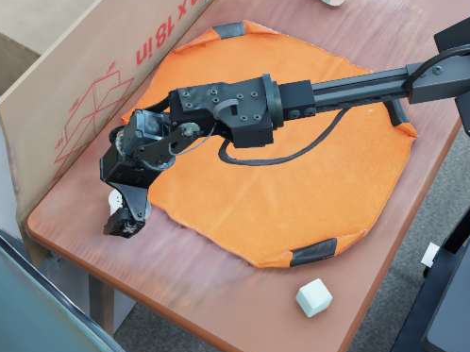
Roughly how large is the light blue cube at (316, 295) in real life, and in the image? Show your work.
Physical size ≈ 3.2 cm
Edge pixels: (301, 306), (327, 288)
Size in the image = sqrt((327 - 301)^2 + (306 - 288)^2) = 32 px
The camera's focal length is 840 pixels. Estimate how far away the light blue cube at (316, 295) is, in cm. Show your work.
Depth = focal length * physical size / size in the image = 840 * 3.2 / 32 = 84.0 cm
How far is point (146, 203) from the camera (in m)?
0.80
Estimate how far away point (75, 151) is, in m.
0.91
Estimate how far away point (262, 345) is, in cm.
82.0
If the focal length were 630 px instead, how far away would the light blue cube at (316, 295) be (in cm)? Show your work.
Depth = focal length * physical size / size in the image = 630 * 3.2 / 32 = 63.0 cm
